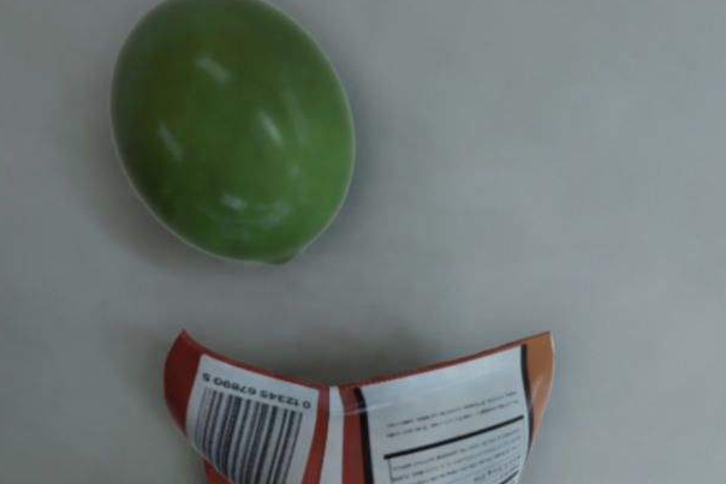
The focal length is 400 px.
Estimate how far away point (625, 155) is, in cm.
13.6
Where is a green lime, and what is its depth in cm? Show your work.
Location: (271, 173)
Edges: (147, 208), (315, 41)
Size in pixels = √((315 - 147)² + (208 - 41)²) = 237 px
True size ≈ 5.4 cm
Depth = focal length · true size / size in pixels = 400 · 5.4 / 237 = 9.1 cm
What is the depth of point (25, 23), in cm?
12.3
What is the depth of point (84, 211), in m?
0.137
